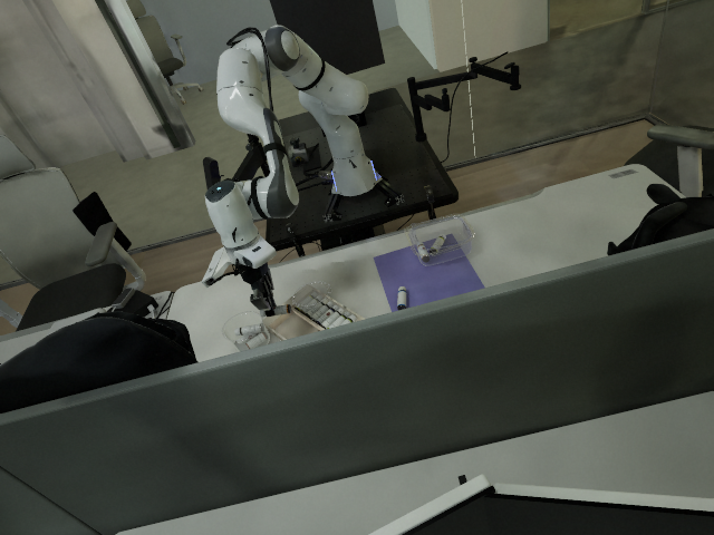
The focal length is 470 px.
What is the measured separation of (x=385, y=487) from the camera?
92.6 centimetres

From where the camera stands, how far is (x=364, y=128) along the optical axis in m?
2.17

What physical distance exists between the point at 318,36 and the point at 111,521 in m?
2.41

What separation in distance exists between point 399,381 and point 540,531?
1.228 ft

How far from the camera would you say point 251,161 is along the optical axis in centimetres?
174.1

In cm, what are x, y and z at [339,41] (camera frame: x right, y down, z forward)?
(-9.5, -124.4, 258.9)

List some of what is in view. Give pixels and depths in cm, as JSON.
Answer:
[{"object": "clear plastic container", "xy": [435, 235], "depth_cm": 138.2}]

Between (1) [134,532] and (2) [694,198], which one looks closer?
(2) [694,198]

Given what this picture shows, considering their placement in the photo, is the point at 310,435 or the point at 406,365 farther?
the point at 310,435

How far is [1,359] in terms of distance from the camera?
61.43 inches

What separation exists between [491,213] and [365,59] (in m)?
1.58

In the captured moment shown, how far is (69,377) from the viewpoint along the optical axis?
2.439 ft

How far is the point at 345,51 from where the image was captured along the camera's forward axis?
2624 millimetres

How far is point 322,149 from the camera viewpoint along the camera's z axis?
6.889 feet

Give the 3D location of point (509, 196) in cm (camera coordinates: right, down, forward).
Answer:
(89.8, -41.8, 277.3)

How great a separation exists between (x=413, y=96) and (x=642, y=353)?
50.29 inches

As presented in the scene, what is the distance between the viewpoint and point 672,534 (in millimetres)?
390

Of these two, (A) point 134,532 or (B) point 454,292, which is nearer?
(A) point 134,532
